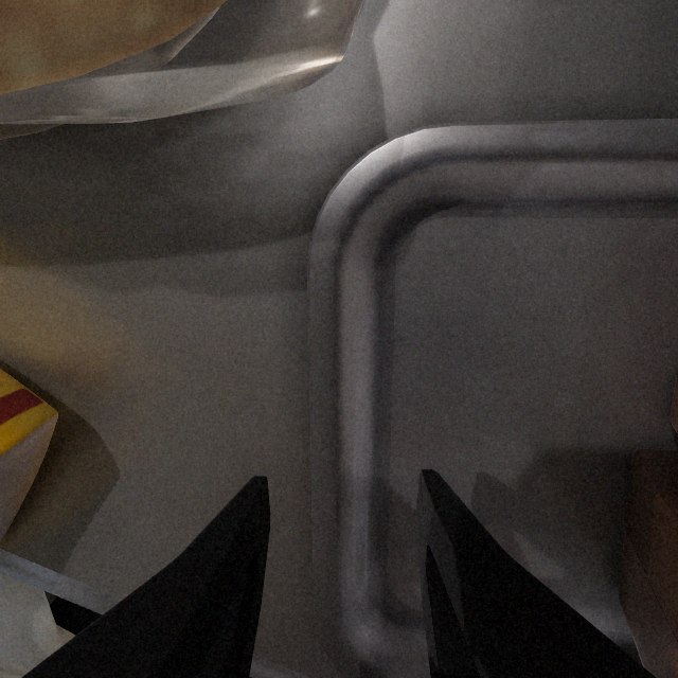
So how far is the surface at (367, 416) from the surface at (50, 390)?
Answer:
About 0.119 m apart.
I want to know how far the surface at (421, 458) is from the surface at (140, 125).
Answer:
That's roughly 0.138 m.
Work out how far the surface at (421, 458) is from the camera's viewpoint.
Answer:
The surface at (421, 458) sits about 0.169 m away.
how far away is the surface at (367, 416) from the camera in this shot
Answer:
Estimated at 0.163 m.
